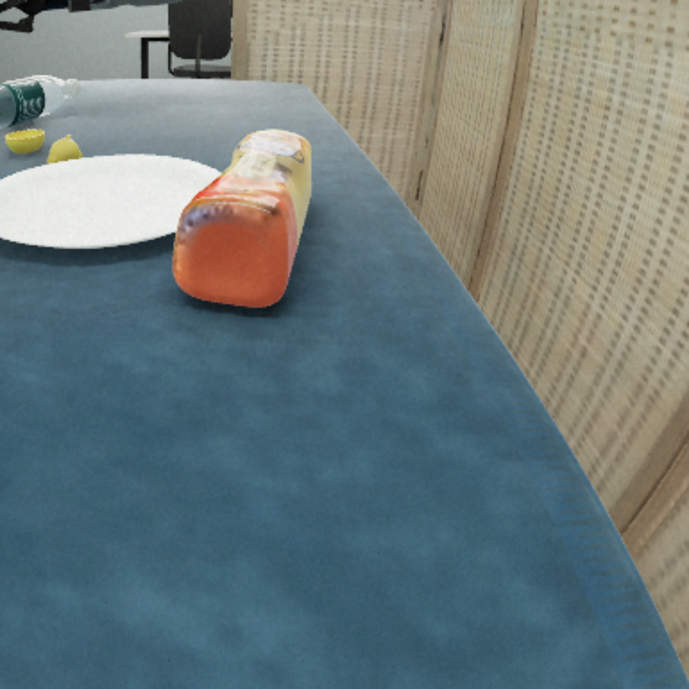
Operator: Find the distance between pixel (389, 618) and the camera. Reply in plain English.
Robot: In camera coordinates, pixel (389, 618) has a depth of 148 millimeters.
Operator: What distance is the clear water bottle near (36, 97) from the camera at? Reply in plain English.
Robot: From where the picture was taken, the clear water bottle near (36, 97) is about 585 millimeters away.
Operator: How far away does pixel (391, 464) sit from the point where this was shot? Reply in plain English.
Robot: In this image, the depth of pixel (391, 464) is roughly 202 millimeters.
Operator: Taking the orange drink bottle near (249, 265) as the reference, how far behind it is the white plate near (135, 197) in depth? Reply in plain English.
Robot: Relative to the camera, the white plate near (135, 197) is deeper than the orange drink bottle near (249, 265) by 126 millimeters.
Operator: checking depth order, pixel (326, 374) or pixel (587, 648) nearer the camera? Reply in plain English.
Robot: Comparing pixel (326, 374) and pixel (587, 648), the smaller distance from the camera belongs to pixel (587, 648).
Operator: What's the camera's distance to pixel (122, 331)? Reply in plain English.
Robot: The camera is separated from pixel (122, 331) by 245 millimeters.
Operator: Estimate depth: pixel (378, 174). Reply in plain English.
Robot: The distance between the lens and pixel (378, 174) is 518 millimeters.
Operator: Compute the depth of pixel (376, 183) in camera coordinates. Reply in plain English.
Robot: From the viewpoint of this photo, pixel (376, 183) is 492 millimeters away.
